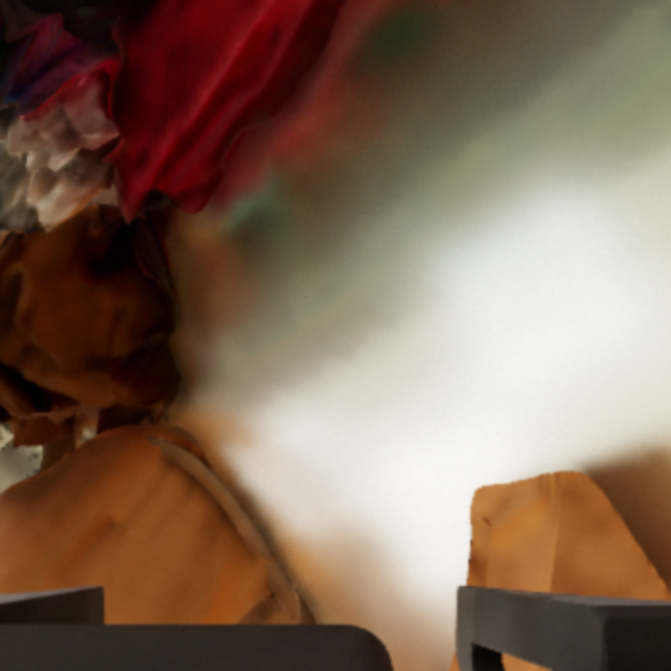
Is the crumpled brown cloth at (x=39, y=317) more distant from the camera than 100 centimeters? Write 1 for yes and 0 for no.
0
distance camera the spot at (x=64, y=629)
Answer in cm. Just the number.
11.5
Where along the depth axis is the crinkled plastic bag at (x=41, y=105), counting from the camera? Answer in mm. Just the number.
376
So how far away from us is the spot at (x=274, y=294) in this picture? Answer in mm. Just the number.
425
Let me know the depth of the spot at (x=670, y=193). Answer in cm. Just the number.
27.9
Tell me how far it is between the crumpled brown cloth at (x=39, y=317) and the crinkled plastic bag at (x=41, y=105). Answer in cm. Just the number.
13.0
